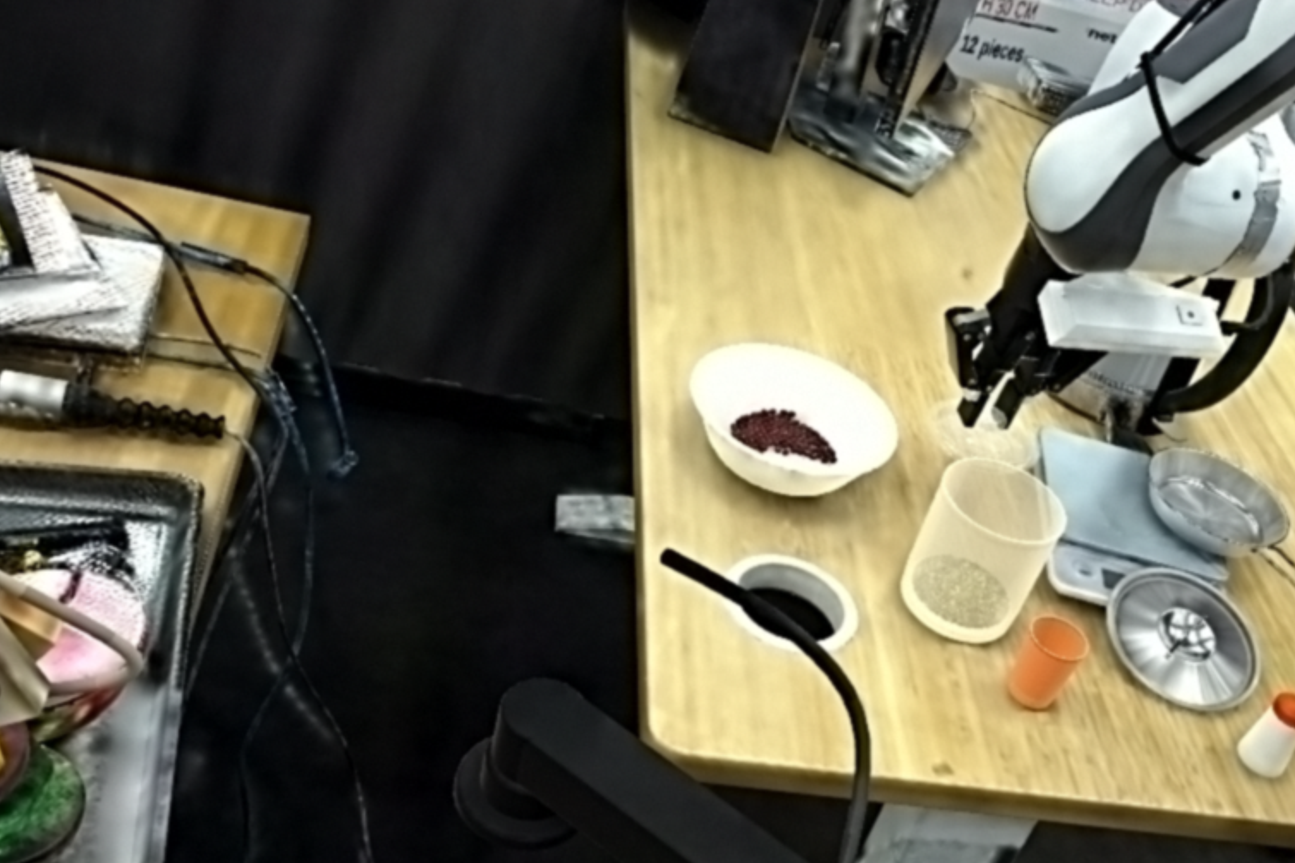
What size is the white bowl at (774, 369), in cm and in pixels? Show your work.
Physical span ~ 15.3 cm
Edge pixels: (689, 382), (886, 460)
Span in pixels = sqrt((886 - 689)**2 + (460 - 382)**2) = 212 px
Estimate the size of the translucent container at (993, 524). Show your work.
Physical span ~ 12.7 cm
Edge pixels: (938, 632), (1020, 469)
Span in pixels = sqrt((1020 - 938)**2 + (632 - 469)**2) = 182 px
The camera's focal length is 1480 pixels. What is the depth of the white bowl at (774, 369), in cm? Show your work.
Depth = focal length * physical span / span in pixels = 1480 * 15.3 / 212 = 106.8 cm
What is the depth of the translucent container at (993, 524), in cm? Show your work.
Depth = focal length * physical span / span in pixels = 1480 * 12.7 / 182 = 103.3 cm
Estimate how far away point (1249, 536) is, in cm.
119.3
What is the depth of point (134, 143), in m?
1.944
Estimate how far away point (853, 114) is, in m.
1.656
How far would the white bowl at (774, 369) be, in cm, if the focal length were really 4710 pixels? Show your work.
Depth = focal length * physical span / span in pixels = 4710 * 15.3 / 212 = 339.9 cm
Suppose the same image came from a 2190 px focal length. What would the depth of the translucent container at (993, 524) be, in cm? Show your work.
Depth = focal length * physical span / span in pixels = 2190 * 12.7 / 182 = 152.8 cm
